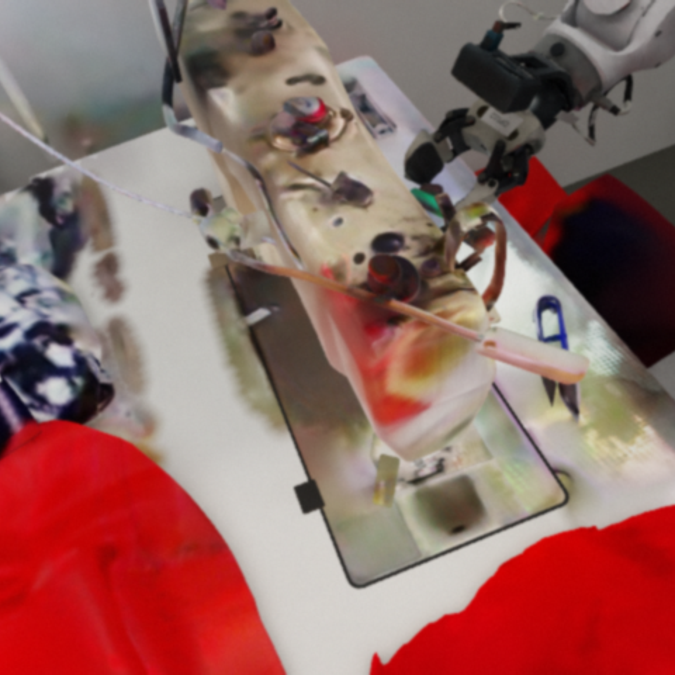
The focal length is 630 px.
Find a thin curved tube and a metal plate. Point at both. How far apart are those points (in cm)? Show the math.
Thin curved tube: pixel (235, 232), depth ≈ 43.2 cm
Metal plate: pixel (454, 515), depth ≈ 48.0 cm
Offset in the image plane ≈ 26.4 cm
Depth offset = 48.0 − 43.2 = 4.8 cm
Distance = √(offset in the image plane² + depth offset²) = √(26.4² + 4.8²) = 26.8 cm
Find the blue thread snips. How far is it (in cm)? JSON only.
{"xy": [543, 303], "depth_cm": 57.1}
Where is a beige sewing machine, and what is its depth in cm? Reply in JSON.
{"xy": [370, 405], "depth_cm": 36.3}
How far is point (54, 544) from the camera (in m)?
0.492
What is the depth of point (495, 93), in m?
0.509
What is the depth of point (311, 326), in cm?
61.5
